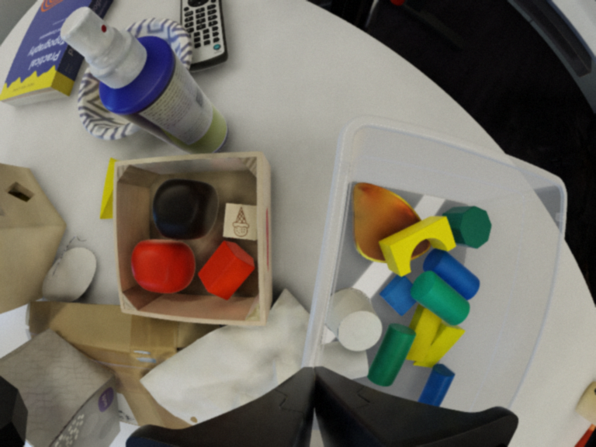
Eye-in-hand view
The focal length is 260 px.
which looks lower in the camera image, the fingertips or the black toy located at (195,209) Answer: the fingertips
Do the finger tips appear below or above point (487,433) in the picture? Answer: above
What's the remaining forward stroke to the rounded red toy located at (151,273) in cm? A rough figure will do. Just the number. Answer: 10
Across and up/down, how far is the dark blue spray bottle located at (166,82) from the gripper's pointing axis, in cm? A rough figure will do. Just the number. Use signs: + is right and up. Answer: (-8, +14)
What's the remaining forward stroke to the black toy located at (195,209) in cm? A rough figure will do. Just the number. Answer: 10
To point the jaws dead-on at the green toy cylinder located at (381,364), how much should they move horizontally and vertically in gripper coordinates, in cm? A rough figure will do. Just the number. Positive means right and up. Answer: (+7, -7)
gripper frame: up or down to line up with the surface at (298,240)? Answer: up
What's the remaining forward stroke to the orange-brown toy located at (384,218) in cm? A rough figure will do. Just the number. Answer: 14
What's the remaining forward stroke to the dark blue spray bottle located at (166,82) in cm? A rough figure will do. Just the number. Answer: 2
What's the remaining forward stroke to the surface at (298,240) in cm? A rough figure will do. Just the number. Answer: 15
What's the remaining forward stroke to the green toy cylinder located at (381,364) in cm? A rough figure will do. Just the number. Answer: 12
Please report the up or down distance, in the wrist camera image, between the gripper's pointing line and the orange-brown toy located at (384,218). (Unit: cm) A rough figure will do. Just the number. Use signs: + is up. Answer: +7
